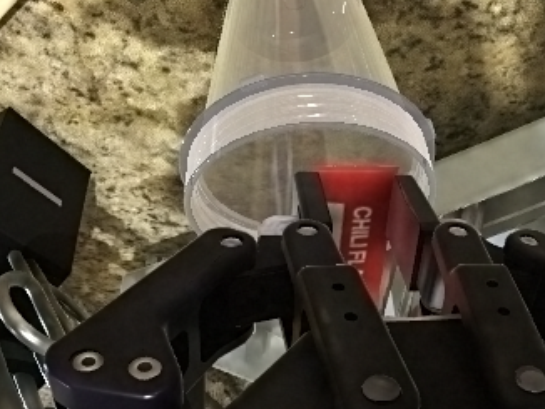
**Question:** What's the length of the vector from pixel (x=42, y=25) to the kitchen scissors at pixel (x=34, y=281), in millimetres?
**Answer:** Just about 166 millimetres.

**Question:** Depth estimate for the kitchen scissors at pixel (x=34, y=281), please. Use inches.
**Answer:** 12.5 inches from the camera.

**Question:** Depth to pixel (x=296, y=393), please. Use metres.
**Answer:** The depth is 0.082 metres.

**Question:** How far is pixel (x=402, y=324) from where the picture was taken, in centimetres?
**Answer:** The depth is 9.9 centimetres.

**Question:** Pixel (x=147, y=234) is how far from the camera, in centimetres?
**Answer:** The depth is 51.7 centimetres.

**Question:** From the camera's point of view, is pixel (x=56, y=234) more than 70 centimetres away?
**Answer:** no

